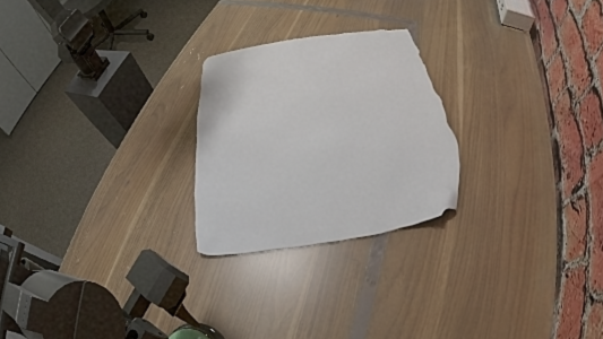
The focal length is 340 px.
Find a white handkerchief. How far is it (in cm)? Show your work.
Position in the image: (301, 153)
Opposite edges: (195, 154), (447, 124)
Size in pixels = √((447 − 195)² + (154 − 124)²) = 254 px
Real size ≈ 40.0 cm
Distance from the camera = focal length × real size ÷ size in pixels = 340 × 40.0 ÷ 254 = 53.5 cm
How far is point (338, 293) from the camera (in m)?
0.390
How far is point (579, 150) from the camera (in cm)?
38.7
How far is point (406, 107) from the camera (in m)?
0.530
